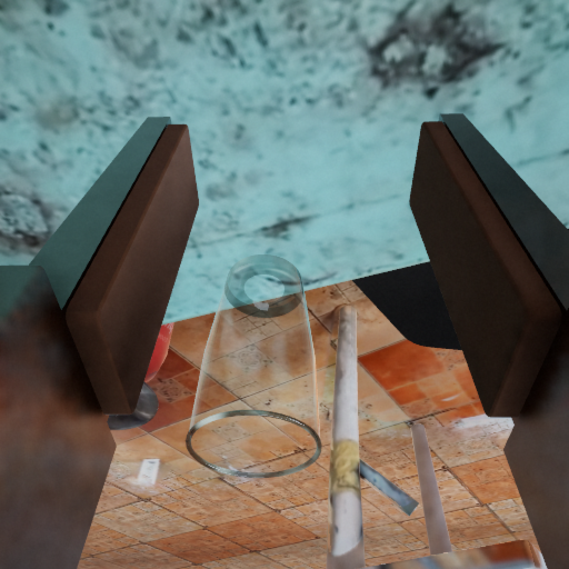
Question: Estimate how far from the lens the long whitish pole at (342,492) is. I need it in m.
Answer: around 0.852 m

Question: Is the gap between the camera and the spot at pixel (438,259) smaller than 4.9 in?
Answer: yes

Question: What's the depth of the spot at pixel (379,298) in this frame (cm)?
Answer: around 70.2 cm

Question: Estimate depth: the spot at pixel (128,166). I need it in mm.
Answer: around 65 mm

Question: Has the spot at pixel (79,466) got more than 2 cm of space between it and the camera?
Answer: yes

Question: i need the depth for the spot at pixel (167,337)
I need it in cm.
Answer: around 95.9 cm

